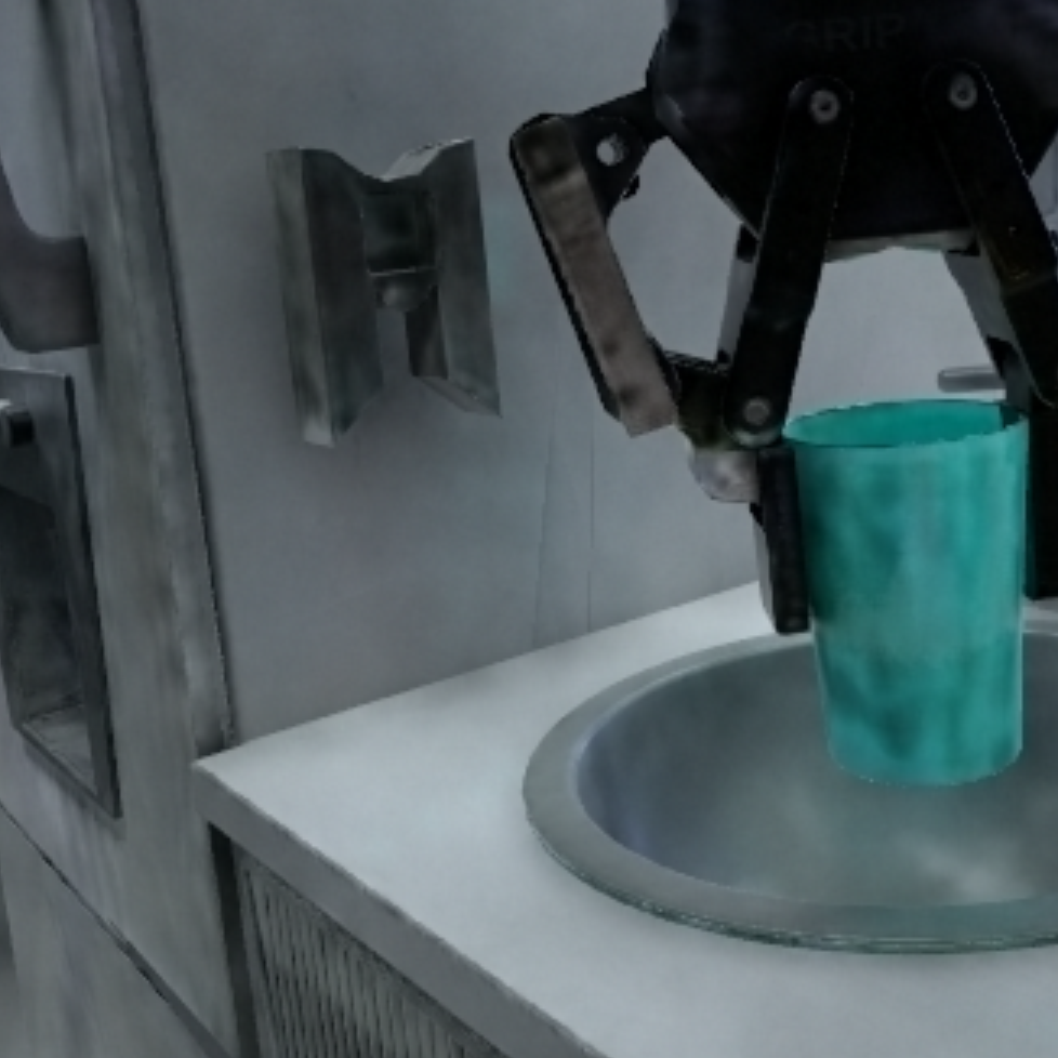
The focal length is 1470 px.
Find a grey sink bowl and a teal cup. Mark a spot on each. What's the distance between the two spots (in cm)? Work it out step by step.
Grey sink bowl: at (731, 819), depth: about 36.0 cm
Teal cup: at (910, 559), depth: about 27.2 cm
Offset across the image: about 8.0 cm
Depth offset = 36.0 - 27.2 = 8.8 cm
Straight-line distance = sqrt(offset across the image^2 + depth offset^2) = sqrt(8.0^2 + 8.8^2) = 11.9 cm
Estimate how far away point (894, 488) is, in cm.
26.9
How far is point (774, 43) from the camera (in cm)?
26.7
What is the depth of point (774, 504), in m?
0.278
